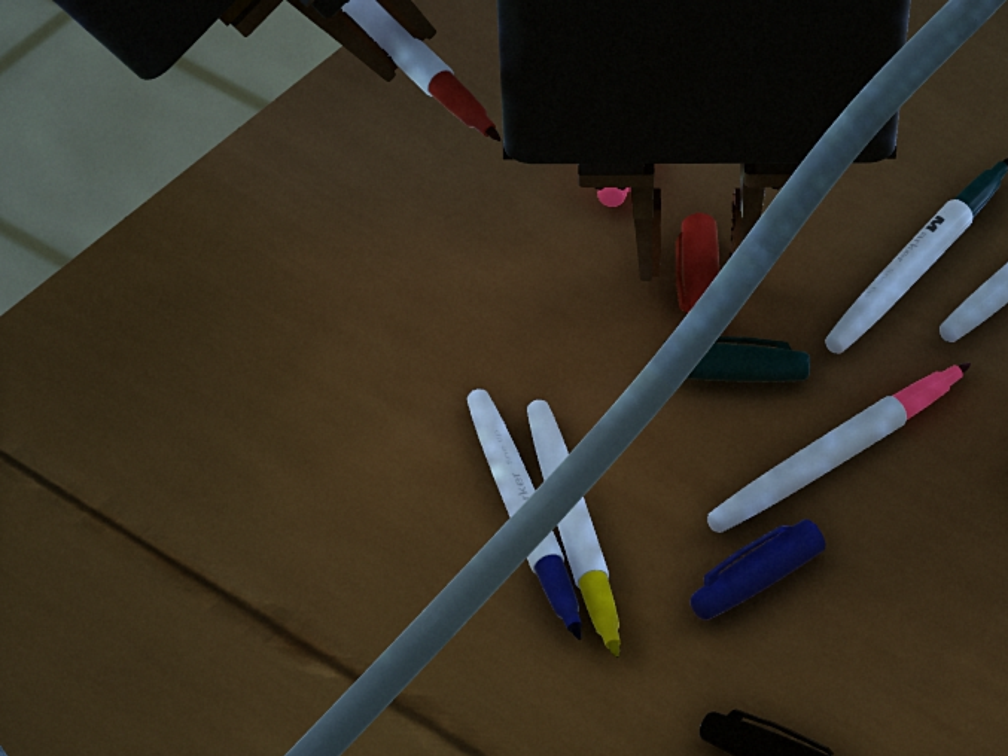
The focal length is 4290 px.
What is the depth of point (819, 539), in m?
1.498
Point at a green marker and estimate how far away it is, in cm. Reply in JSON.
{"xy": [858, 325], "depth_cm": 157.2}
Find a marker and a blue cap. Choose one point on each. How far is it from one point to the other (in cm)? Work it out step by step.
Marker: pixel (837, 453), depth ≈ 152.8 cm
Blue cap: pixel (716, 594), depth ≈ 148.0 cm
Gap across the image ≈ 6.6 cm
Depth gap = 152.8 - 148.0 = 4.8 cm
Straight-line distance = √(gap across the image² + depth gap²) = √(6.6² + 4.8²) = 8.2 cm
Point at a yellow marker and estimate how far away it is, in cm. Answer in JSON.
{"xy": [605, 621], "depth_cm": 147.4}
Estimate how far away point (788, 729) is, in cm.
143.4
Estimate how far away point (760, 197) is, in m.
1.552
